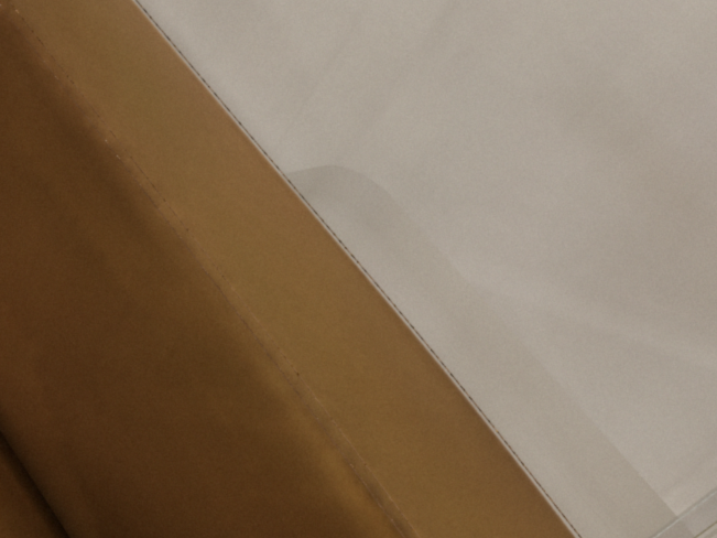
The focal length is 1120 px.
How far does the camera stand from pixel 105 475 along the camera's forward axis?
0.678 metres

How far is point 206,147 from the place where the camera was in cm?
65.1

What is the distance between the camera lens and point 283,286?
1.971ft

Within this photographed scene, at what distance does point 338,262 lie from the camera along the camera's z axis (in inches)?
25.23

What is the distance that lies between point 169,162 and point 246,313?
107 mm

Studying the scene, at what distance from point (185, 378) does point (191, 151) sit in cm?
13.1

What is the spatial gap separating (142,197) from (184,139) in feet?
0.185

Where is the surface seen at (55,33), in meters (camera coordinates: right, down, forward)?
(-0.179, -0.140, 0.652)

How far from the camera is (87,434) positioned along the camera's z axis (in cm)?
68.2

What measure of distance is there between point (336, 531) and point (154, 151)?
232 millimetres

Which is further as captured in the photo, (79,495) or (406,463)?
(79,495)

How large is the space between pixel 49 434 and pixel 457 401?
0.899ft

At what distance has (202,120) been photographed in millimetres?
667

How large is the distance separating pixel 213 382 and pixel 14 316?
0.185 meters

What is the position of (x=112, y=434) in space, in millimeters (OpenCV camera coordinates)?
(-148, 100, 664)

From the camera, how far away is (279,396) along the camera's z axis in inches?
22.33

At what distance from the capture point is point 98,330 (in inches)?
25.65

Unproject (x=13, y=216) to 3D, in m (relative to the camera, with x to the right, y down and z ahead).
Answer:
(-0.215, -0.033, 0.683)

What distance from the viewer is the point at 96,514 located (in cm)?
69.3
